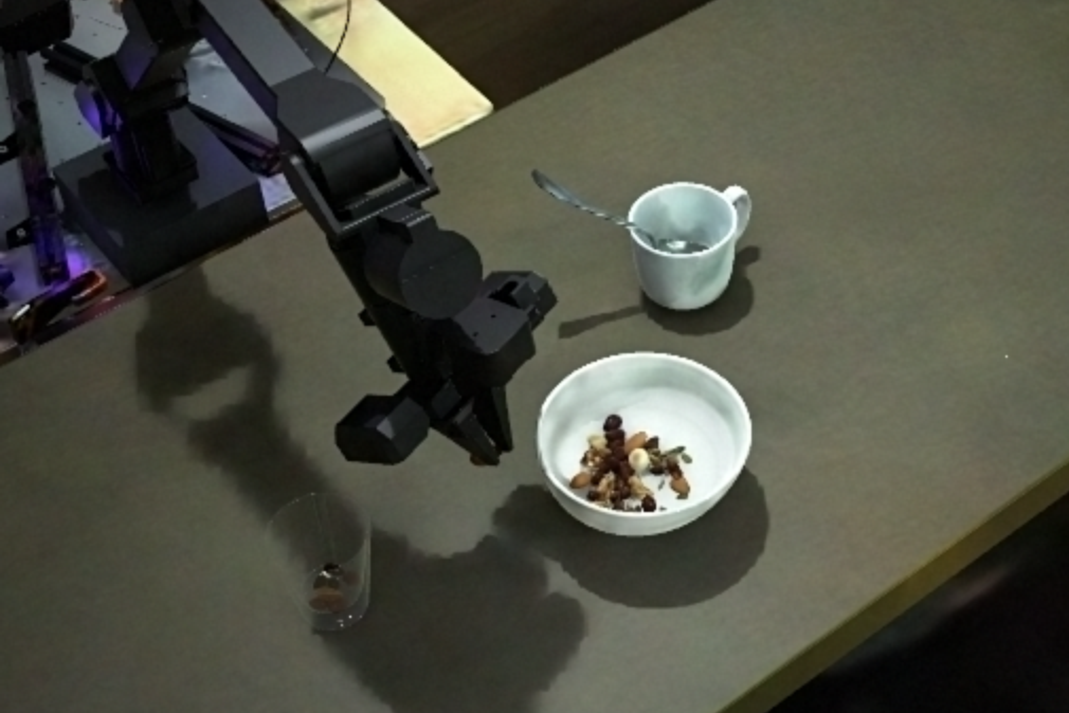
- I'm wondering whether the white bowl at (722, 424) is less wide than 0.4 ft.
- no
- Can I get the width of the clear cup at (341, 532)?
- about 0.2 ft
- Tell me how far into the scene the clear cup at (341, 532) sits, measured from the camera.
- about 4.6 ft
